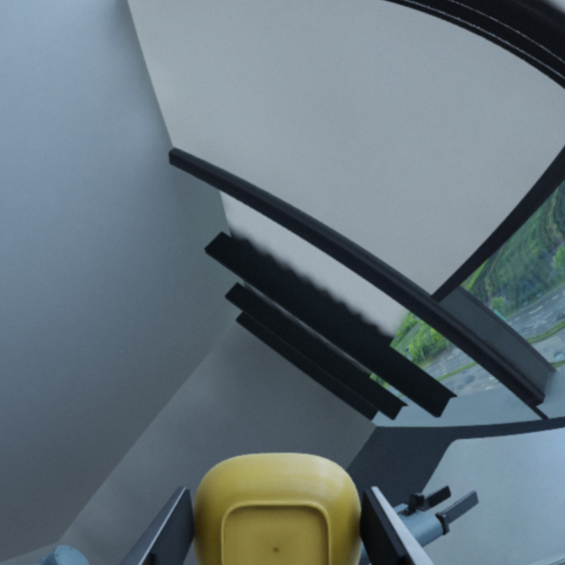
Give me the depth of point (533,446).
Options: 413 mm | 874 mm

413 mm

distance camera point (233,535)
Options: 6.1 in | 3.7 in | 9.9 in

3.7 in

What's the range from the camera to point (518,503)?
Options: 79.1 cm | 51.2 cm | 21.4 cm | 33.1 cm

33.1 cm

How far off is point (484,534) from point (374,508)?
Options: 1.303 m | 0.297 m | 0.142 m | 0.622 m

0.622 m

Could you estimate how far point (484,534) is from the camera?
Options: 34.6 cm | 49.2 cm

34.6 cm

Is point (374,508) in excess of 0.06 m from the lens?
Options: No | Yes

Yes

